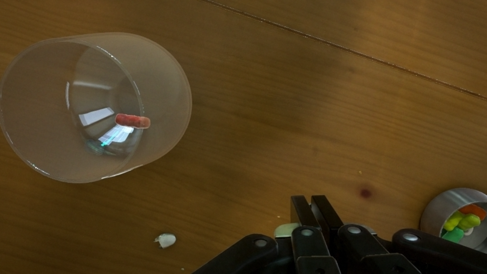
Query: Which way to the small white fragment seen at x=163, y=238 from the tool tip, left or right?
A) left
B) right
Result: A
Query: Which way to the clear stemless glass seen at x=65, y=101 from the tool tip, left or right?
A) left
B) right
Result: A
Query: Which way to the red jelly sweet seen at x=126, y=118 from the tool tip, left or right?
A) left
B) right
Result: A
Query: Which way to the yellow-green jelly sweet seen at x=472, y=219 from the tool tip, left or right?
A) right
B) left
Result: A
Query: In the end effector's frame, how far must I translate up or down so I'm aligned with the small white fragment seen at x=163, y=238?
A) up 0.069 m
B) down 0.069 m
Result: B
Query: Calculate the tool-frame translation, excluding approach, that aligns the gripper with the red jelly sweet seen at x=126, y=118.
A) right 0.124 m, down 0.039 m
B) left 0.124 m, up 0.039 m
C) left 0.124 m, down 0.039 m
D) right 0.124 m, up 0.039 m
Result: B
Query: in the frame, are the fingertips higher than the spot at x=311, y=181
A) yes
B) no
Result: B
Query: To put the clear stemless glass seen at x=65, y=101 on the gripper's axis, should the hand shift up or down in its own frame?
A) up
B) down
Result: A
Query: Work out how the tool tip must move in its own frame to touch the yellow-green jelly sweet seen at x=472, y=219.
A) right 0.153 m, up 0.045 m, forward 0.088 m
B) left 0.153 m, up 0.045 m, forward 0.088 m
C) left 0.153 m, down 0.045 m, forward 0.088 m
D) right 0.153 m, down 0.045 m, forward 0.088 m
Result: D
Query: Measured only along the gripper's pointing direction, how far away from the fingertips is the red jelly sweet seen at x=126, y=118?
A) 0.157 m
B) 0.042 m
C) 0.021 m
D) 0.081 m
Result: D
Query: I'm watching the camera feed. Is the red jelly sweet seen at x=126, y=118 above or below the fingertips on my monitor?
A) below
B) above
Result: B
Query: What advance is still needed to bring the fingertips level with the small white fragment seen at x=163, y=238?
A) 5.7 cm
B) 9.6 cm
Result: B
